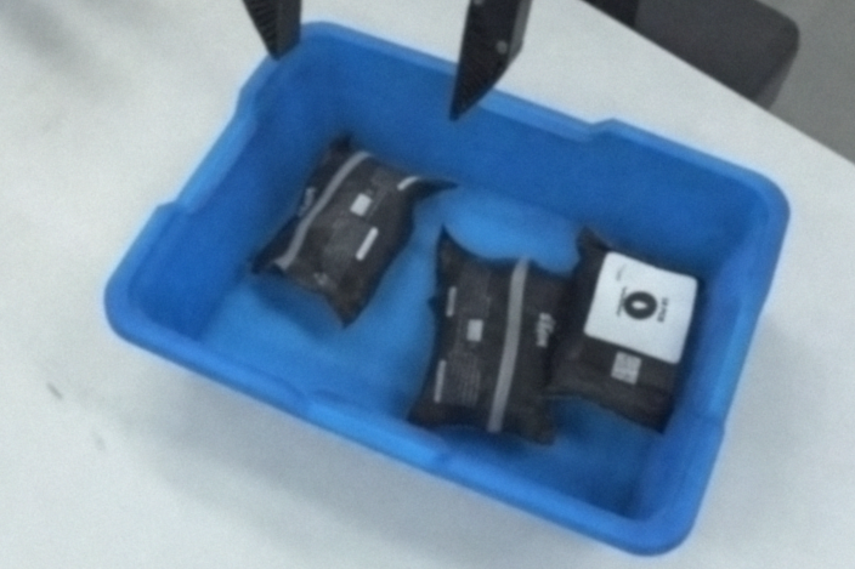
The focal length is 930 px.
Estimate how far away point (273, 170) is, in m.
0.577
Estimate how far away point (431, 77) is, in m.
0.563
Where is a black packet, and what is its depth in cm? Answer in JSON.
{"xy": [332, 262], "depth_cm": 54.7}
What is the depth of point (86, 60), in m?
0.658
